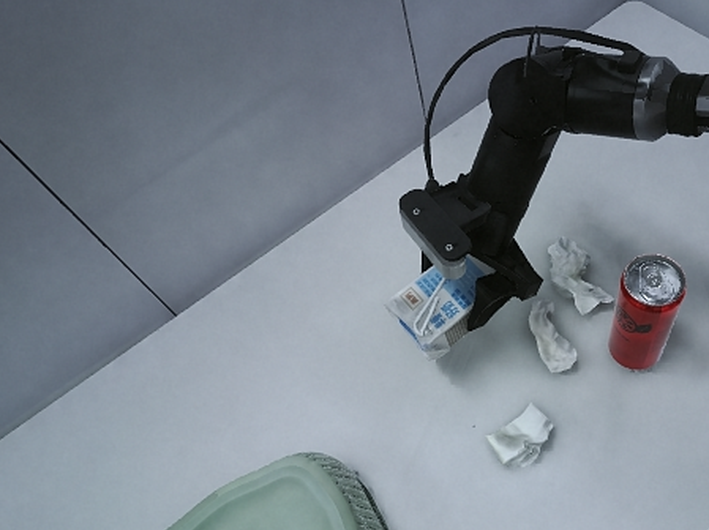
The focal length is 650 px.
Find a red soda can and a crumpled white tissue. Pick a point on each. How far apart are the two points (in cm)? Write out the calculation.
Red soda can: pixel (652, 320), depth ~ 58.4 cm
Crumpled white tissue: pixel (570, 264), depth ~ 73.2 cm
Offset across the image ~ 7.1 cm
Depth offset = 73.2 - 58.4 = 14.8 cm
Straight-line distance = sqrt(offset across the image**2 + depth offset**2) = sqrt(7.1**2 + 14.8**2) = 16.4 cm
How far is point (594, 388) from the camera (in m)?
0.684
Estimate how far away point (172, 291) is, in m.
0.775
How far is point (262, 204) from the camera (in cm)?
77.7
